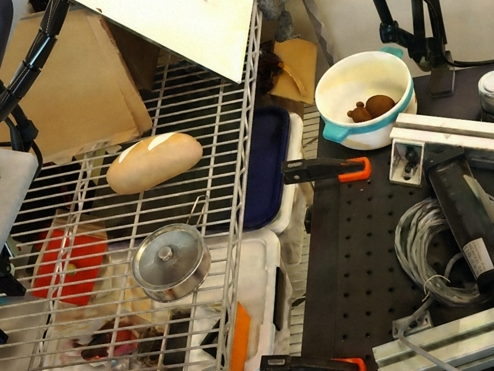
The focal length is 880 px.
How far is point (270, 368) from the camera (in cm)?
89.8
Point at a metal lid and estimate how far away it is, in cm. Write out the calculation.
Location: (176, 246)
Edges: (139, 285), (196, 228)
Size in pixels = sqrt((196 - 139)^2 + (285 - 228)^2) = 81 px
Actual size: about 9.9 cm
Distance from the camera = focal length * actual size / size in pixels = 880 * 9.9 / 81 = 107.6 cm
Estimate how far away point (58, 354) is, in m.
1.646
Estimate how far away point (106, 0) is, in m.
1.254
